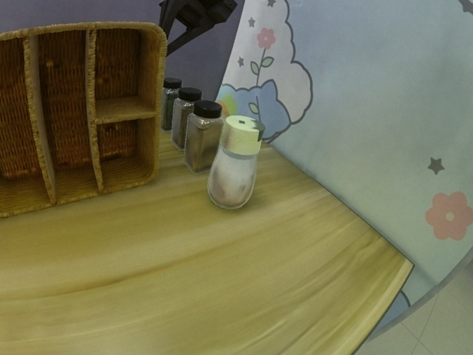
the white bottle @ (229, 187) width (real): 57 millimetres.
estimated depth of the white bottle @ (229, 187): 279 millimetres.
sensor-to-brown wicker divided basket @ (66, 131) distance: 272 millimetres.
